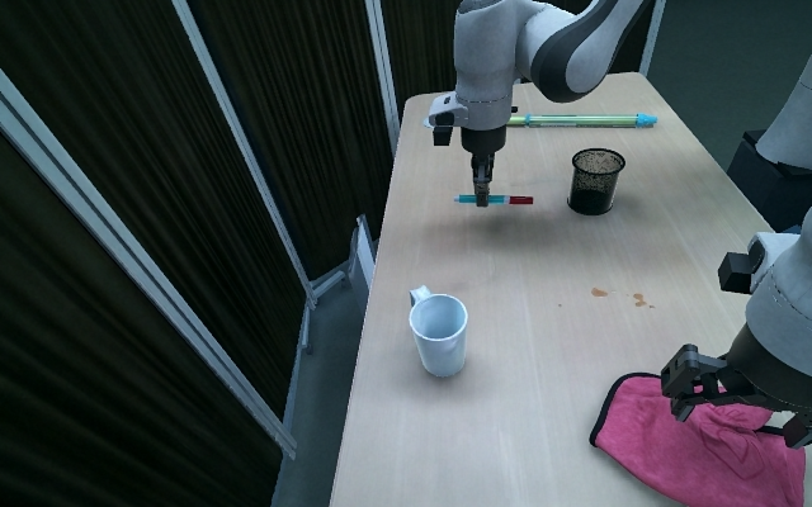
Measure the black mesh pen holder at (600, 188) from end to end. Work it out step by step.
Actual size ≈ 12.7 cm
Endpoints: (592, 215), (600, 148)
Apparent size = √((600 - 592)² + (215 - 148)²) = 67 px
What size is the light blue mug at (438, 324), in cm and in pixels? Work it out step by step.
Actual size ≈ 11.9 cm
Endpoints: (438, 294), (438, 376)
Apparent size = 376 - 294 = 82 px
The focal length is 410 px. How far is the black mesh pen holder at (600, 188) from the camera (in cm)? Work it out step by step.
Depth = focal length · actual size / apparent size = 410 · 12.7 / 67 = 77.7 cm
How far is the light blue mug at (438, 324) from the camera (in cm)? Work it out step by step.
Depth = focal length · actual size / apparent size = 410 · 11.9 / 82 = 59.5 cm
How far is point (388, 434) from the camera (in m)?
0.548
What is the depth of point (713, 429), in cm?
42.9
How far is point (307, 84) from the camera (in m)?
1.103
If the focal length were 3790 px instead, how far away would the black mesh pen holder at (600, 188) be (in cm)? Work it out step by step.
Depth = focal length · actual size / apparent size = 3790 · 12.7 / 67 = 718.4 cm
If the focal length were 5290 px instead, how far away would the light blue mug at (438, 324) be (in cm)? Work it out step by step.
Depth = focal length · actual size / apparent size = 5290 · 11.9 / 82 = 767.7 cm
